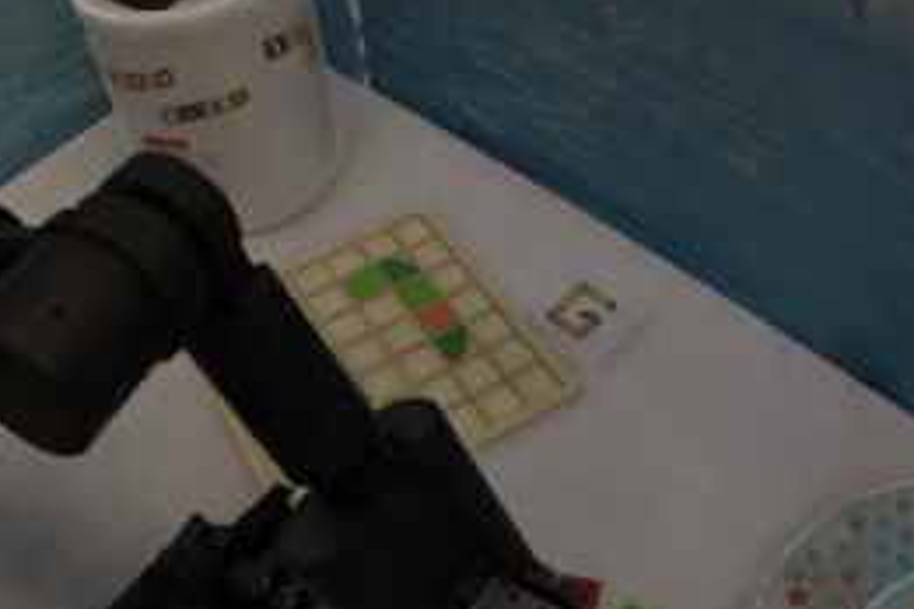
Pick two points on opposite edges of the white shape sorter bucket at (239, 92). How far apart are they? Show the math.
True size ≈ 16.6 cm
Edges: (126, 142), (329, 87)
Apparent size = √((329 - 126)² + (142 - 87)²) = 210 px
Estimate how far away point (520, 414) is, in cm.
68.2
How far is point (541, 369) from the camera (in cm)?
70.7
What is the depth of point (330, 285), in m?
0.778
